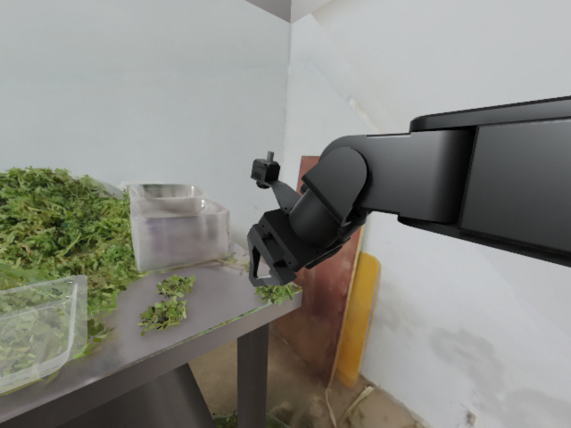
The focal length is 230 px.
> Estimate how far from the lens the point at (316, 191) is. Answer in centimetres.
20.0 cm
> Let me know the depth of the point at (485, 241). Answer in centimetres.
13.5 cm
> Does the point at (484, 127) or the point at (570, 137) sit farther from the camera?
The point at (484, 127)
